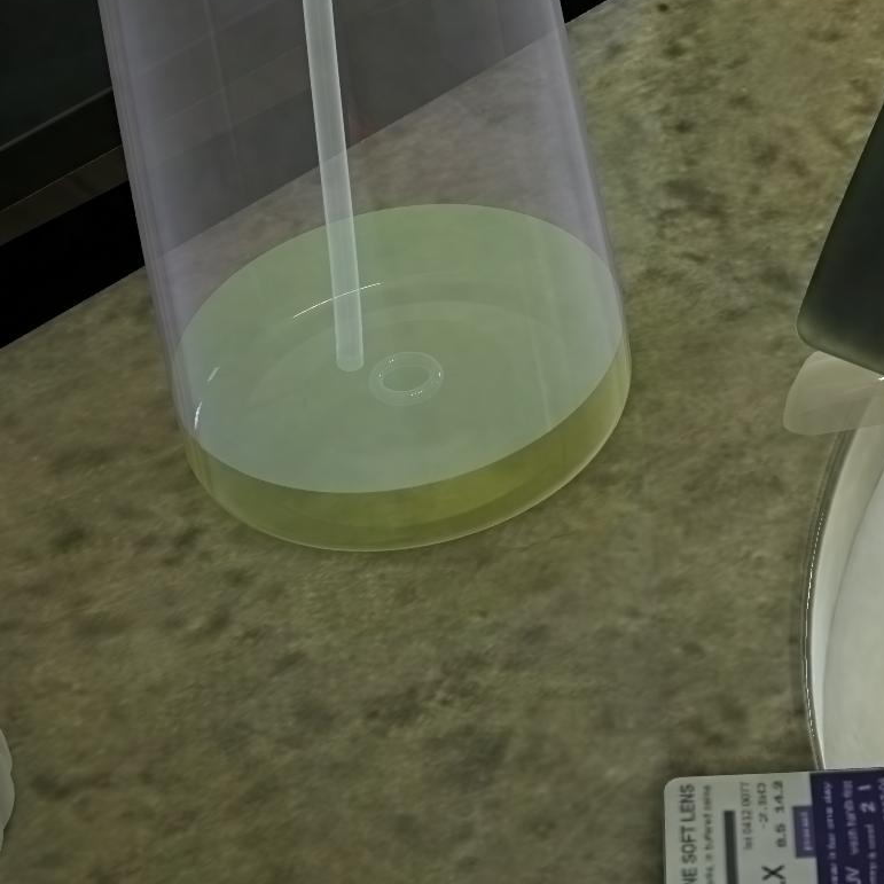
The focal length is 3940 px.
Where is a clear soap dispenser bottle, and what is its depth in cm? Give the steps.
Position in the image: (350, 102)
Opposite edges: (131, 197), (582, 107)
Apparent span = sqrt((582 - 131)^2 + (197 - 107)^2) = 460 px
Actual span ≈ 7.6 cm
Depth = focal length * actual span / apparent span = 3940 * 7.6 / 460 = 65.1 cm
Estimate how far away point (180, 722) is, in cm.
65.4
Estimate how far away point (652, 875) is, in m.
0.618
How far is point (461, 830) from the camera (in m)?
0.629
